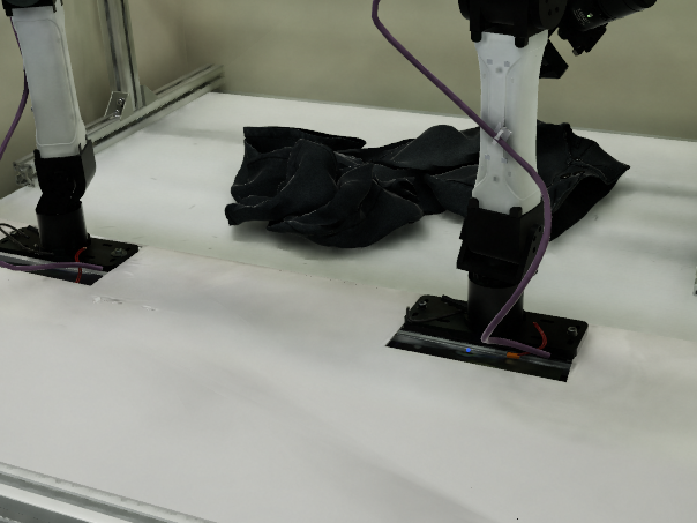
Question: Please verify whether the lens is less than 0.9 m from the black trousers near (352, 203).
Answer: No.

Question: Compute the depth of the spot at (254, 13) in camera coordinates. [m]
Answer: 2.13 m.

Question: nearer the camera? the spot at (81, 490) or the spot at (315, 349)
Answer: The spot at (81, 490).

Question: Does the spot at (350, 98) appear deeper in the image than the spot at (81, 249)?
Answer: Yes.

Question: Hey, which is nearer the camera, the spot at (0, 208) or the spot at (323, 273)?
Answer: The spot at (323, 273).

